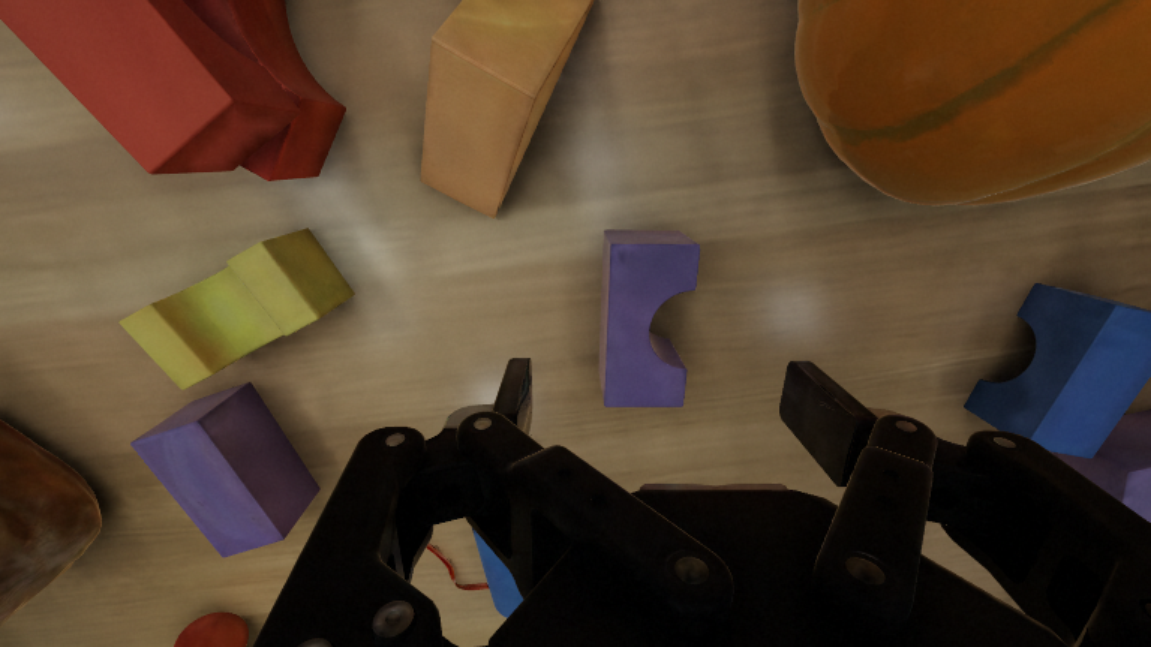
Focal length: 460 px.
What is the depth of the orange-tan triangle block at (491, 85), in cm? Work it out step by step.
Physical size ≈ 4.7 cm
Opposite edges: (430, 58), (543, 109)
Apparent size = √((543 − 430)² + (109 − 58)²) = 124 px
Depth = focal length × physical size / apparent size = 460 × 4.7 / 124 = 17.4 cm
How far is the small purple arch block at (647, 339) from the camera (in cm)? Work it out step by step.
Physical size ≈ 8.0 cm
Opposite edges: (645, 407), (651, 230)
Apparent size = √((651 − 645)² + (407 − 230)²) = 177 px
Depth = focal length × physical size / apparent size = 460 × 8.0 / 177 = 20.8 cm
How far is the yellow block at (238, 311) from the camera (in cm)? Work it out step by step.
Physical size ≈ 3.7 cm
Opposite edges: (216, 272), (259, 347)
Apparent size = √((259 − 216)² + (347 − 272)²) = 86 px
Depth = focal length × physical size / apparent size = 460 × 3.7 / 86 = 19.8 cm
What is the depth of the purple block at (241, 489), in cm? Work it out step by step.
Physical size ≈ 8.3 cm
Opposite edges: (185, 406), (276, 541)
Apparent size = √((276 − 185)² + (541 − 406)²) = 163 px
Depth = focal length × physical size / apparent size = 460 × 8.3 / 163 = 23.4 cm
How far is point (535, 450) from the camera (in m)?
0.097
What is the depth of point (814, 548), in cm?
7.7
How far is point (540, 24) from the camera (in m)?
0.166
